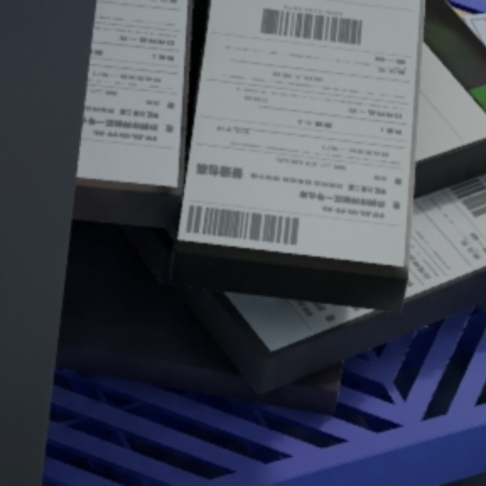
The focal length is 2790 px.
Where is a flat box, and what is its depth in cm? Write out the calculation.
Location: (341, 226)
Edge pixels: (190, 132), (414, 157)
Size in pixels = sqrt((414 - 190)^2 + (157 - 132)^2) = 225 px
Real size: about 7.9 cm
Depth = focal length * real size / size in pixels = 2790 * 7.9 / 225 = 98.0 cm
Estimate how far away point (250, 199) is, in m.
0.955
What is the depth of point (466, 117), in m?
1.035
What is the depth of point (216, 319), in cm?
98.6
